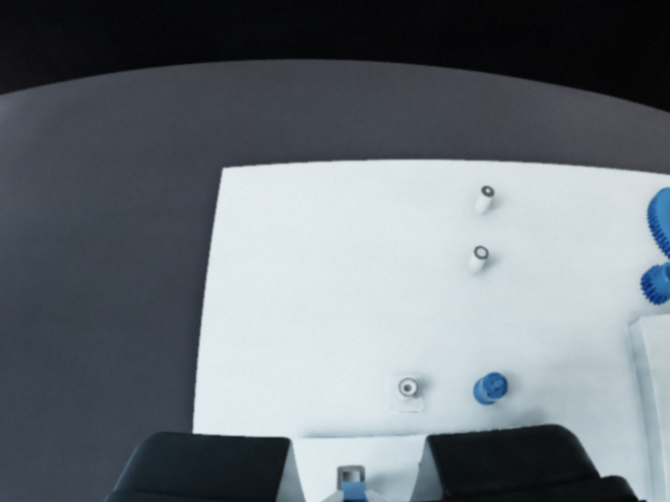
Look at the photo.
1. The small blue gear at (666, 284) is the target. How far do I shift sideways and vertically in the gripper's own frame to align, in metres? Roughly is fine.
Right: 0.18 metres and up: 0.06 metres.
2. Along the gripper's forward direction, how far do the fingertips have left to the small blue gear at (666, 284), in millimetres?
77 millimetres.
